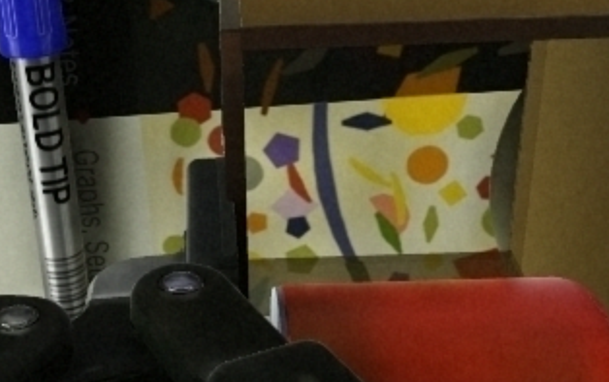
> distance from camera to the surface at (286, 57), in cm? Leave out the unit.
30.9
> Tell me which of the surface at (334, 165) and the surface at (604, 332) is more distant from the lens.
surface at (334, 165)
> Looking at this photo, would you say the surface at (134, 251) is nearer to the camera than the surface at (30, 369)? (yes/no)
no
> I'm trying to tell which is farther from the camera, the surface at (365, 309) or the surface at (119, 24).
surface at (119, 24)
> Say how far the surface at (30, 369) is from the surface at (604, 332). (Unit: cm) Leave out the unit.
8.6
